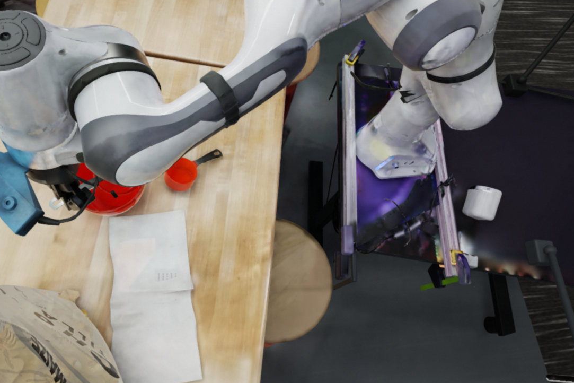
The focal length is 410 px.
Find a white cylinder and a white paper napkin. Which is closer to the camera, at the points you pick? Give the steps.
White cylinder: pixel (486, 204), depth ~ 102.4 cm
White paper napkin: pixel (158, 356), depth ~ 71.2 cm
Depths: 71.2 < 102.4
Closer to the camera: white paper napkin
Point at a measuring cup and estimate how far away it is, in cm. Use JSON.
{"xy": [178, 177], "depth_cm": 82.7}
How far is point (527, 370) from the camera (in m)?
1.74
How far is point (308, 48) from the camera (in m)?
0.44
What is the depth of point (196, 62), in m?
0.95
